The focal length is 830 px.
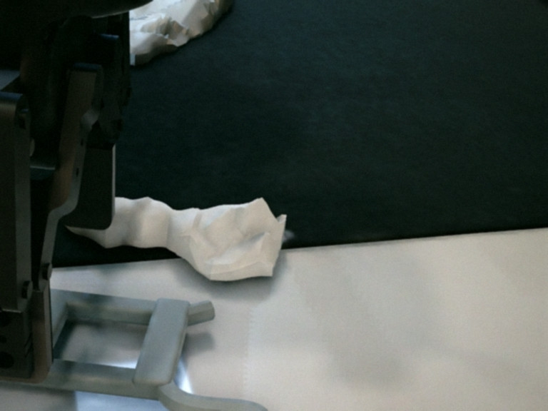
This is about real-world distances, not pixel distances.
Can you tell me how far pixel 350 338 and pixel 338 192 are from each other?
119mm

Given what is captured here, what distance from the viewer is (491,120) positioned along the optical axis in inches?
21.79

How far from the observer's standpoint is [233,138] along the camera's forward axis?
491mm

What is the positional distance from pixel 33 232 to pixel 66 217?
106 millimetres

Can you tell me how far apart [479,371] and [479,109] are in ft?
0.895

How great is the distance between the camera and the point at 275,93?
0.557 m

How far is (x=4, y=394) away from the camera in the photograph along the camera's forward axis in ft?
0.983

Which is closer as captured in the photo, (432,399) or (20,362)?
(20,362)

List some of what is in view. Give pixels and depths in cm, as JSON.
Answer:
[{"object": "grey plastic bracket", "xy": [178, 314], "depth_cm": 32.7}, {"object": "crumpled white tissue", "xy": [217, 255], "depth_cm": 36.9}]

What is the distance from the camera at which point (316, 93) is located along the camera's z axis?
1.851 feet

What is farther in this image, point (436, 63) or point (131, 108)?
point (436, 63)

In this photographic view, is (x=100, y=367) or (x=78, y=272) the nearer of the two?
(x=100, y=367)

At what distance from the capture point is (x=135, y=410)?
0.981ft

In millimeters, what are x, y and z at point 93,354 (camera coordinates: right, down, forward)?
(-70, 58, 323)

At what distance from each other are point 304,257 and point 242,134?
12.7cm

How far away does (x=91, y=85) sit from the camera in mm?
243

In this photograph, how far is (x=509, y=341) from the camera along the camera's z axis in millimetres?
355

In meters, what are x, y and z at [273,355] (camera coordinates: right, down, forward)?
(0.000, 0.060, 0.332)
